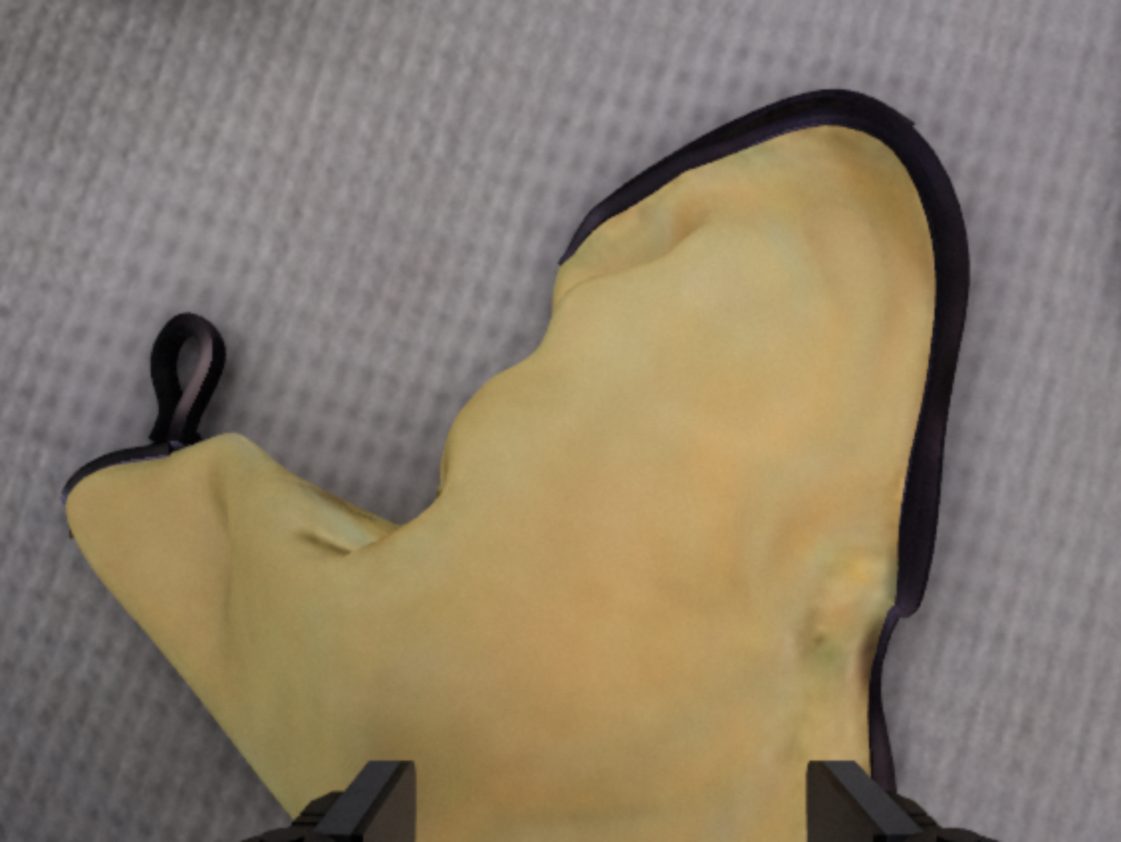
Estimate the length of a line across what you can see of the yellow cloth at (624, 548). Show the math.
Physical size: about 22.6 cm
Opposite edges: (200, 700), (946, 434)
Size in the image = sqrt((946 - 200)^2 + (700 - 434)^2) = 792 px
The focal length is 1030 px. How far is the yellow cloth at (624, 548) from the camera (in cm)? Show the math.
Depth = focal length * physical size / size in the image = 1030 * 22.6 / 792 = 29.4 cm
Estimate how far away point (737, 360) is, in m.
0.30
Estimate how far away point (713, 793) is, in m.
0.28
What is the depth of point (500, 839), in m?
0.27
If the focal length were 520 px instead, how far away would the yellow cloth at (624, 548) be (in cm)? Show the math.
Depth = focal length * physical size / size in the image = 520 * 22.6 / 792 = 14.8 cm
